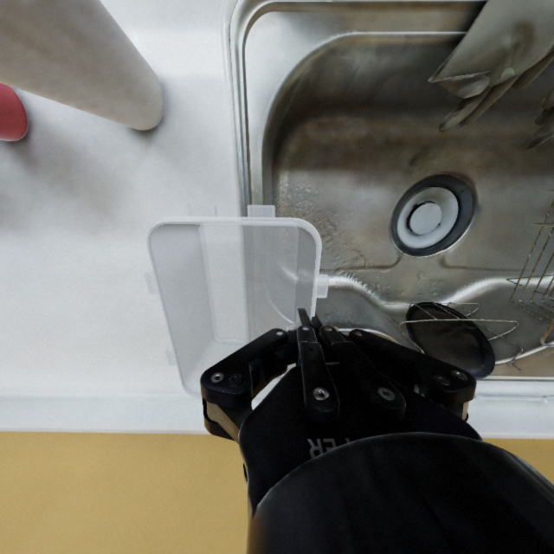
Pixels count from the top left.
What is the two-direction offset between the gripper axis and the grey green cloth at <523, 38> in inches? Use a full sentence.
Lining the jaws up with the grey green cloth at <523, 38> requires a translation of 8.7 inches right and 10.6 inches up.
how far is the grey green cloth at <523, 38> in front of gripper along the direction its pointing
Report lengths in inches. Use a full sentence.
The gripper's remaining advance to be level with the grey green cloth at <523, 38> is 2.5 inches.
